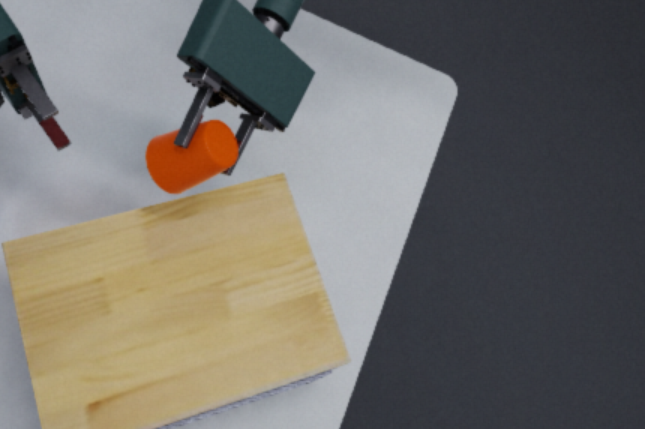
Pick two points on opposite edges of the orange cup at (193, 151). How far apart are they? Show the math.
Real size ≈ 10.1 cm
Edge pixels: (150, 173), (232, 132)
Size in the image = √((232 − 150)² + (173 − 132)²) = 92 px
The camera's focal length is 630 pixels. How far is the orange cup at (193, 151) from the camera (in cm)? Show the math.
Depth = focal length × real size / size in the image = 630 × 10.1 / 92 = 69.2 cm
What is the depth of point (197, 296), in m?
0.766
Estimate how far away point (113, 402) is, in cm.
71.2
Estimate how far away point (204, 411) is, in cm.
72.6
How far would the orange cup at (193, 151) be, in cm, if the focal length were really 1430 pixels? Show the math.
Depth = focal length × real size / size in the image = 1430 × 10.1 / 92 = 157.0 cm
